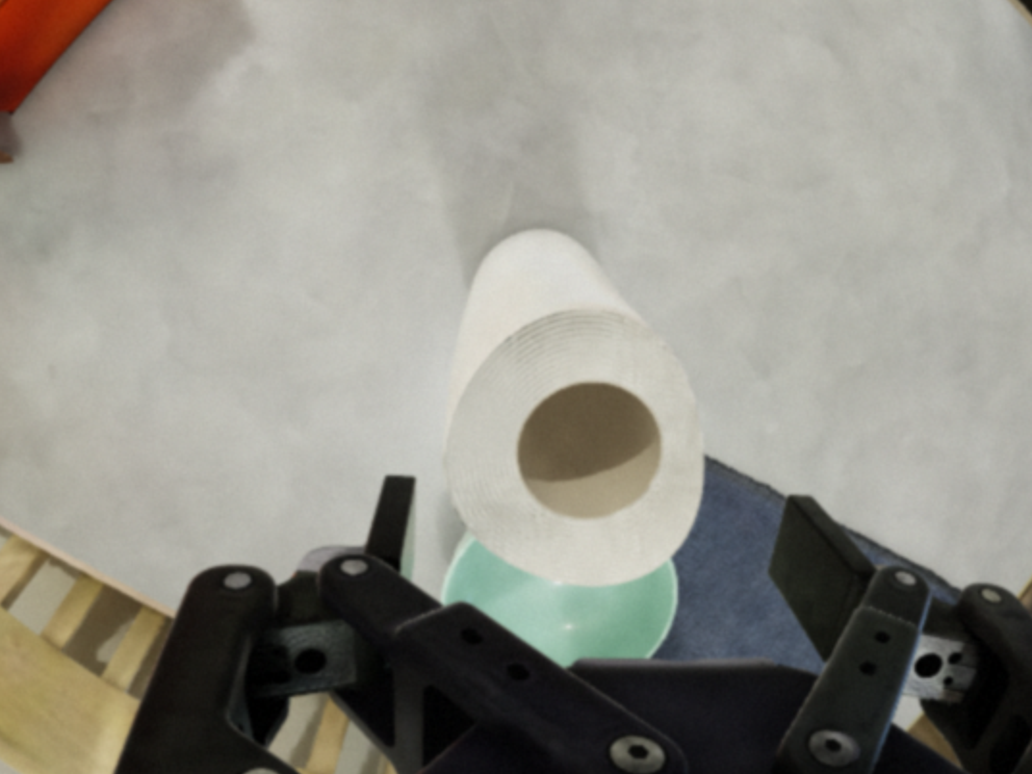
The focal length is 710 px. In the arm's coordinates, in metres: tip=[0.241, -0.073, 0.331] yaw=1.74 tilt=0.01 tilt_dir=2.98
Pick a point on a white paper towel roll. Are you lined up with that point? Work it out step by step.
White paper towel roll: pixel (555, 401)
Where the gripper would land: (523, 302)
Gap right in the picture ≈ 0.004 m
Gap up in the picture ≈ -0.014 m
Picture right, in the arm's axes = (cos(yaw), sin(yaw)) = (cos(1.74), sin(1.74)) = (-0.168, 0.986)
Picture up, in the arm's axes = (-sin(yaw), cos(yaw)) = (-0.986, -0.168)
Move = gap right · picture right + gap up · picture up = 0.004 · (-0.168, 0.986) + (-0.014) · (-0.986, -0.168) = (0.013, 0.006) m
Target = tip + move = (0.241, -0.073) + (0.013, 0.006) = (0.254, -0.067) m
Length of the move = √(0.013² + 0.006²) = 0.014 m
Lined up (within 0.02 m)? 0.014 < 0.02, so yes
